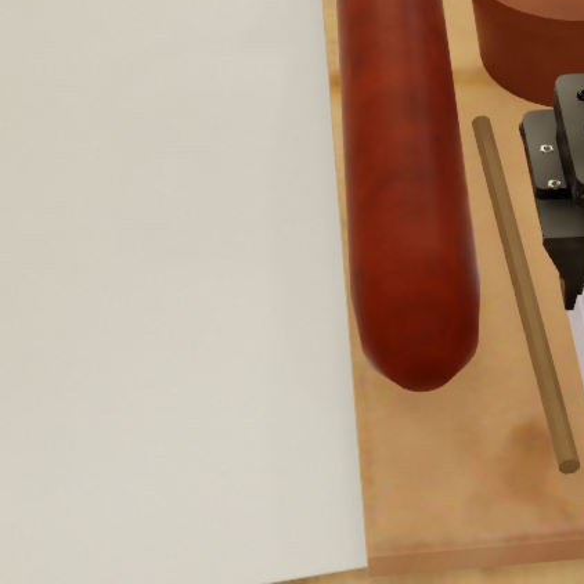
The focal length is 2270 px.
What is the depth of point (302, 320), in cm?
99.1
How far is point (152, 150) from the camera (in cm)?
107.6
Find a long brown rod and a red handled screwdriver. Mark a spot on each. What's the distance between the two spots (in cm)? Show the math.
Long brown rod: pixel (529, 318), depth ≈ 96.6 cm
Red handled screwdriver: pixel (408, 222), depth ≈ 94.3 cm
Difference in the image plane ≈ 6.5 cm
Depth difference = 96.6 − 94.3 = 2.3 cm
Distance = √(difference in the image plane² + depth difference²) = √(6.5² + 2.3²) = 6.9 cm
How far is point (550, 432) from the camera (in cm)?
92.3
